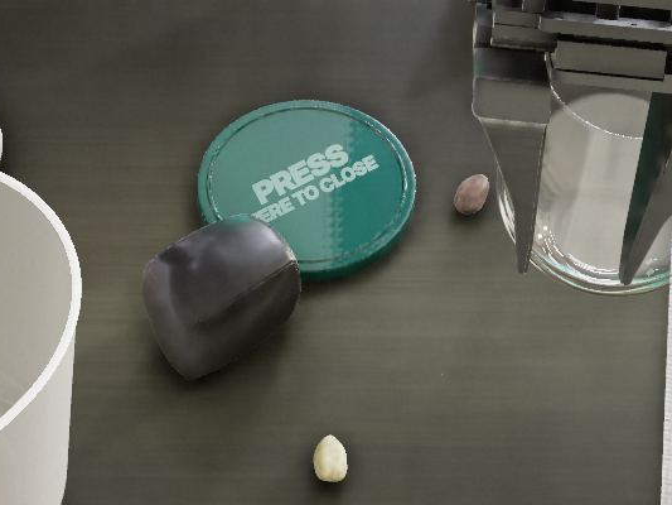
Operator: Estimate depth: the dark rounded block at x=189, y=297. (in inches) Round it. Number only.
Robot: 28
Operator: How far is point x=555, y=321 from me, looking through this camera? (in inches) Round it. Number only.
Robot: 30
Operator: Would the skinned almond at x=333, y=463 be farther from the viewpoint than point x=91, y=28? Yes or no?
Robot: no
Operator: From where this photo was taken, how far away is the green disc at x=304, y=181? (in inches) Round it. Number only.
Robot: 31
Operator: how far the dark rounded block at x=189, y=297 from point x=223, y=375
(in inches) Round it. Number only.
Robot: 2
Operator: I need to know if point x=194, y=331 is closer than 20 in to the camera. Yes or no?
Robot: no
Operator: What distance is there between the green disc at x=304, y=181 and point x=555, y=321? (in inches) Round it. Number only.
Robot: 5
